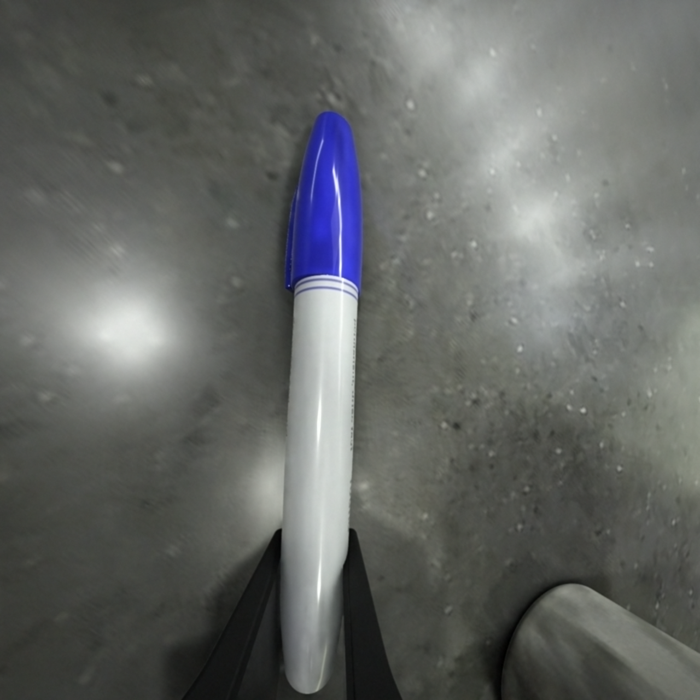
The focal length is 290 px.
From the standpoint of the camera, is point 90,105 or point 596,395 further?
point 596,395

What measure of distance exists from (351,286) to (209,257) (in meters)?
0.045

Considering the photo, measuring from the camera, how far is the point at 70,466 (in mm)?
73

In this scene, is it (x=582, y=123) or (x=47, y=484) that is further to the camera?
(x=582, y=123)

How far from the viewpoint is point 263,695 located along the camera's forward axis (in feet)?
0.172

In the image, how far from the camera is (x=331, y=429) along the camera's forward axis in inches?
2.46

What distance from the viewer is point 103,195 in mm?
77

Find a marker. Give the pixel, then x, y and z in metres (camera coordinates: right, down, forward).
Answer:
(314, 370), at (-0.008, 0.005, 0.064)

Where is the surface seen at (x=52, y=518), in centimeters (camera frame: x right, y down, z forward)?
(-7.4, 4.2, 7.2)

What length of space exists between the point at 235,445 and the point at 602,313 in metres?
0.172

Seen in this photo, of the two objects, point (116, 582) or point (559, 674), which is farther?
point (559, 674)

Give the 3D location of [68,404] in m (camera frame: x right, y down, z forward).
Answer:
(-0.071, 0.014, 0.073)

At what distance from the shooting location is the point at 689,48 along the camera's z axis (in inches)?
6.75

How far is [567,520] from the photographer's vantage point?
0.128 metres

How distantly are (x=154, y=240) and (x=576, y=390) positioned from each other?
174 mm

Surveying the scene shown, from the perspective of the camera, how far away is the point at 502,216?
121 mm

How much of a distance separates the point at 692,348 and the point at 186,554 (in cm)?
26.0

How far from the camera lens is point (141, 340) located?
7.9cm
